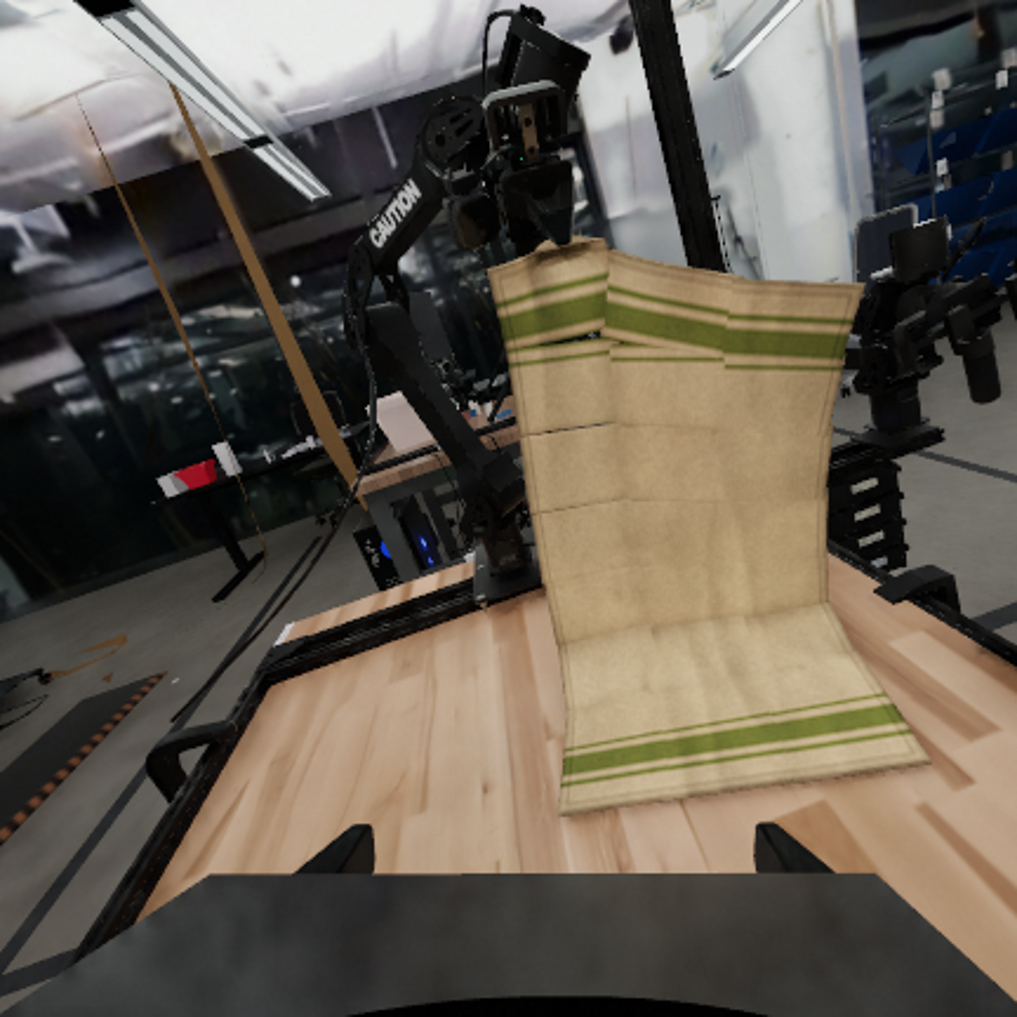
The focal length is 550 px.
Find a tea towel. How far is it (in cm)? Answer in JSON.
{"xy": [709, 429], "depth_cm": 46.4}
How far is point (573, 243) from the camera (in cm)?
42.5
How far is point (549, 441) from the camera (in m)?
0.477
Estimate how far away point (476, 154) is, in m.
0.542
